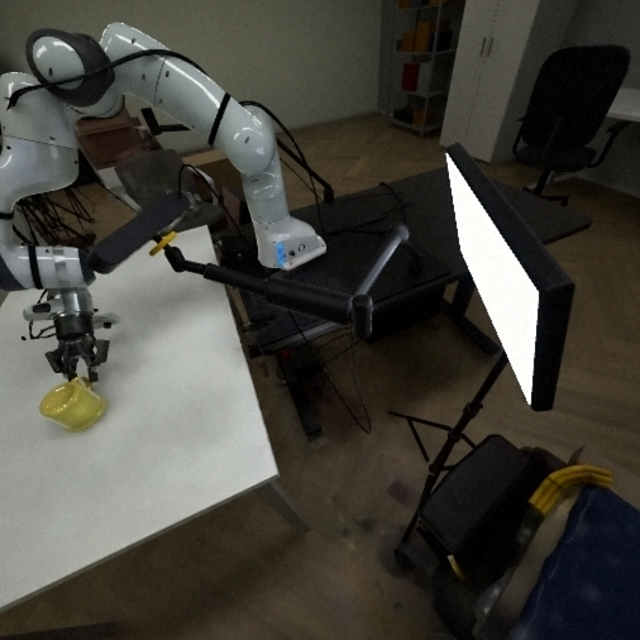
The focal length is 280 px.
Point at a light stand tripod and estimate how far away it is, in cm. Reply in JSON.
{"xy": [467, 412], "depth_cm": 75.6}
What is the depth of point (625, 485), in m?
0.67
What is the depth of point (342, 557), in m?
1.03
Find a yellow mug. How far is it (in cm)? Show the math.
Pixel: (68, 396)
Opposite edges: (56, 386), (89, 426)
Size in the image = √((89 - 56)² + (426 - 386)²) = 52 px
Actual size ≈ 11.9 cm
Distance from the camera = focal length × actual size / size in the image = 280 × 11.9 / 52 = 64.1 cm
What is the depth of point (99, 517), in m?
0.54
